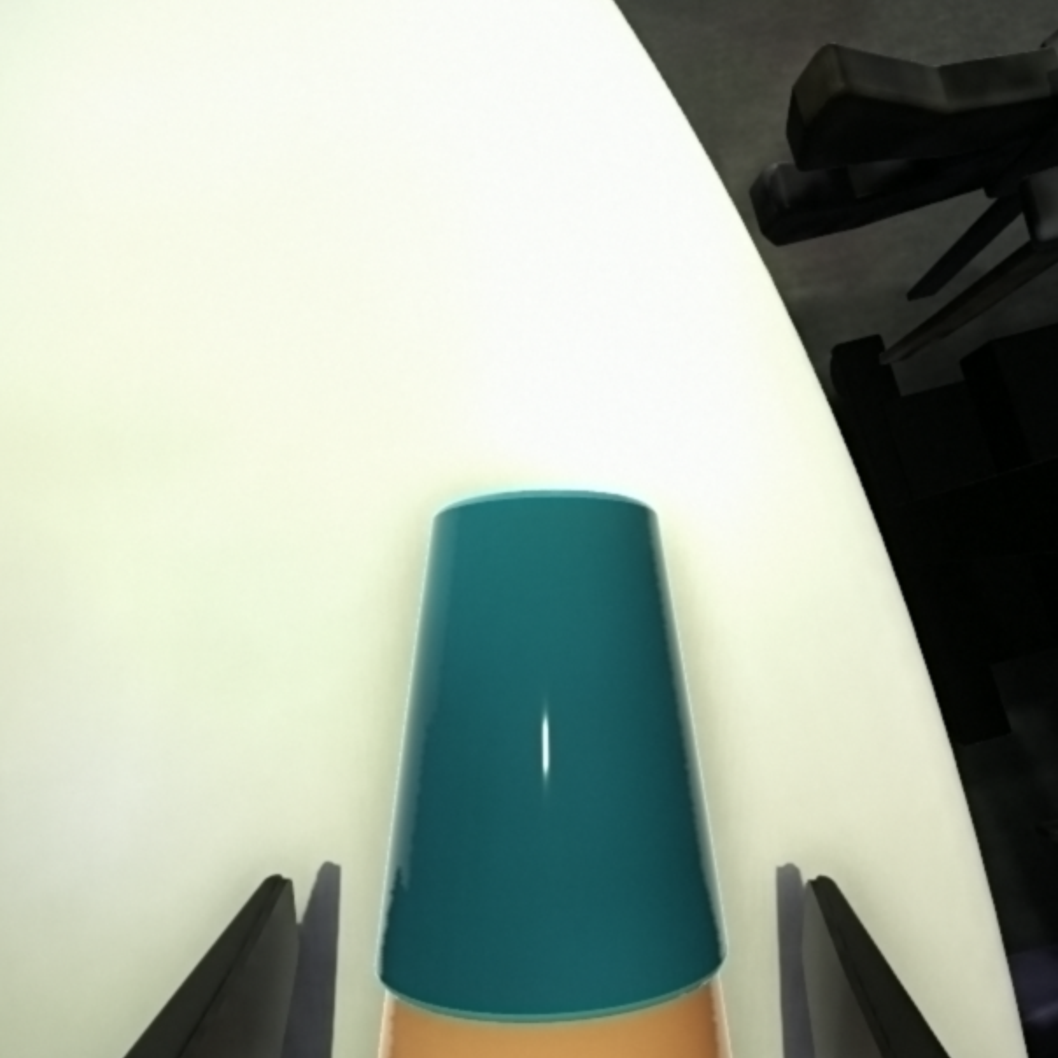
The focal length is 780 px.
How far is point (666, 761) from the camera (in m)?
0.085
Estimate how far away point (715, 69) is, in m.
1.306
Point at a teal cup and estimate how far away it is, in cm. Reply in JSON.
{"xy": [538, 920], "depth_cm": 7.5}
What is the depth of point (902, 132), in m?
0.186
